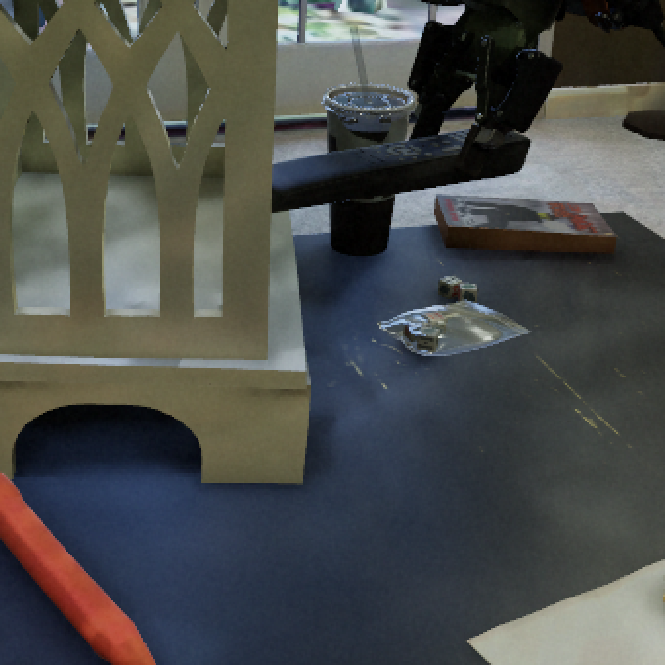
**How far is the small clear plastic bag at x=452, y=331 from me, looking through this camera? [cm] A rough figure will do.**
100 cm

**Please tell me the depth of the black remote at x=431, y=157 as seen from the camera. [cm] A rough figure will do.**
89 cm

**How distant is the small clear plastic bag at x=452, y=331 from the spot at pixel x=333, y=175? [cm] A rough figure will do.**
21 cm

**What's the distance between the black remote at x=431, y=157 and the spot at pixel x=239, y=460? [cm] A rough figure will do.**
28 cm

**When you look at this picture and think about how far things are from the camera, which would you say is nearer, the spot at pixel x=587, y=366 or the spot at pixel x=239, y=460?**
the spot at pixel x=239, y=460

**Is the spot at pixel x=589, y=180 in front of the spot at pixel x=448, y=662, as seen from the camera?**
nope

